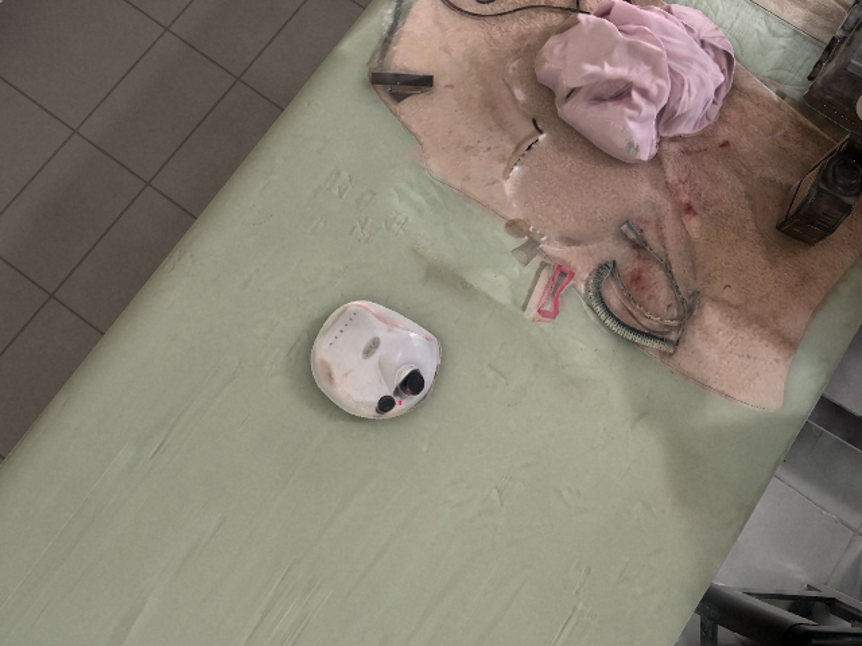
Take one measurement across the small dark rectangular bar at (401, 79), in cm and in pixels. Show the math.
True size ≈ 8.0 cm
Edge pixels: (371, 78), (433, 81)
Size in pixels = √((433 − 371)² + (81 − 78)²) = 62 px
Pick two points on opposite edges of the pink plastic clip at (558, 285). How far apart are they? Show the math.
True size ≈ 6.9 cm
Edge pixels: (547, 318), (565, 267)
Size in pixels = √((565 − 547)² + (318 − 267)²) = 54 px
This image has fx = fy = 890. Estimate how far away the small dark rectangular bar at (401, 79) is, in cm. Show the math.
Depth = focal length × true size / size in pixels = 890 × 8.0 / 62 = 114.8 cm
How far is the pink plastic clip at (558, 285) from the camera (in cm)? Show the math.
Depth = focal length × true size / size in pixels = 890 × 6.9 / 54 = 113.7 cm
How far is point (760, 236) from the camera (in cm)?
114.3
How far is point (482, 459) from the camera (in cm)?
107.5
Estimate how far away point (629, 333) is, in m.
1.10
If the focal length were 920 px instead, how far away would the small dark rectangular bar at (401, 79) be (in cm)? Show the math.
Depth = focal length × true size / size in pixels = 920 × 8.0 / 62 = 118.7 cm
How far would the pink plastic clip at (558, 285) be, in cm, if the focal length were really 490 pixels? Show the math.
Depth = focal length × true size / size in pixels = 490 × 6.9 / 54 = 62.6 cm
